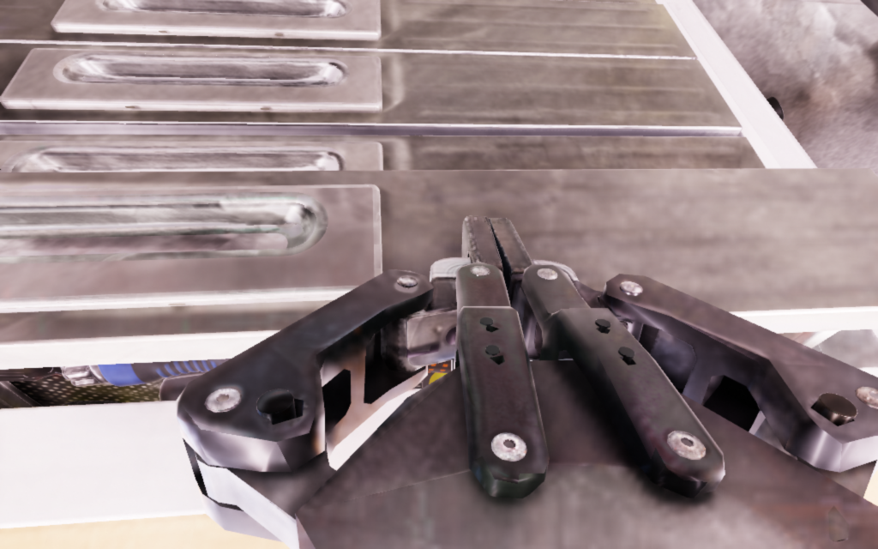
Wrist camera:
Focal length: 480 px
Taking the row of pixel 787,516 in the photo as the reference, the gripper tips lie above it.
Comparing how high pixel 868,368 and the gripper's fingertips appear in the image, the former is lower.
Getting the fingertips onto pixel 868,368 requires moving 17.3 centimetres right, 6.7 centimetres down and 0.6 centimetres forward.
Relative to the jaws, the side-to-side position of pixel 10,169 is 21.7 centimetres left.
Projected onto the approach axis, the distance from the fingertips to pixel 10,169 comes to 9.4 centimetres.
